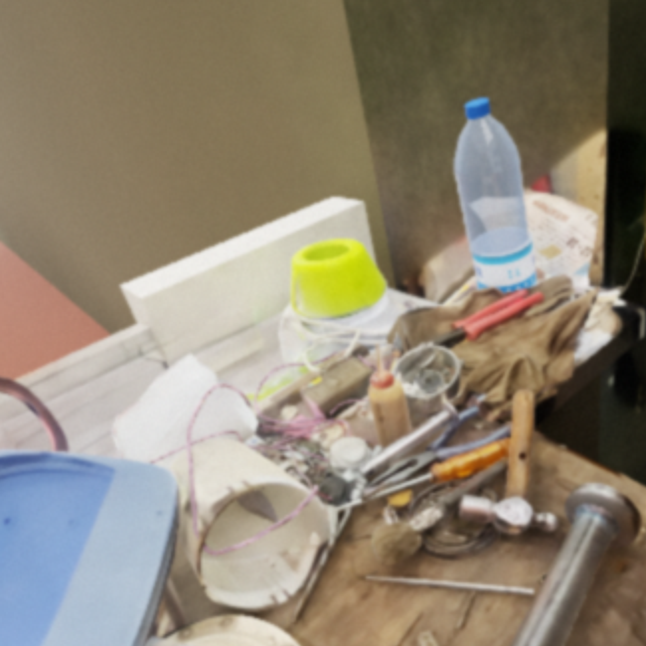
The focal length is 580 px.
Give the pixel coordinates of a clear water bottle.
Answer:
[507, 271]

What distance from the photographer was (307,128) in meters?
1.256

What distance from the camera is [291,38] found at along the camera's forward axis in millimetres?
1168

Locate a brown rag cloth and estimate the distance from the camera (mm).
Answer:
(519,350), 678 mm

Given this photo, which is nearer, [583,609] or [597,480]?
[583,609]

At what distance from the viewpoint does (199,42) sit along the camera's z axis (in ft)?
4.811

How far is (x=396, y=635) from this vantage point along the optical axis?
1.467 feet

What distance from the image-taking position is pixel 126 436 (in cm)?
57.3

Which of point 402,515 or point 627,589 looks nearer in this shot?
point 627,589

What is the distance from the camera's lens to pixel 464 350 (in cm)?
72.1

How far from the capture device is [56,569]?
429 millimetres

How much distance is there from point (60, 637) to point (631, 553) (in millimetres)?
439

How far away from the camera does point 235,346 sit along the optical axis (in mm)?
1014

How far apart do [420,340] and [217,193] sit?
1.185 meters

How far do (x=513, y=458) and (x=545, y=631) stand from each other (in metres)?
0.184

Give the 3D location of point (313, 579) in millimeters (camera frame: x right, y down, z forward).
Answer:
(-8, 228, 505)

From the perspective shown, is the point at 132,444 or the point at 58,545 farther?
the point at 132,444

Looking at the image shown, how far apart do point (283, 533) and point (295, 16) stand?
958 millimetres

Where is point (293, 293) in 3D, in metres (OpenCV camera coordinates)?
(-0.041, -0.042, 0.863)
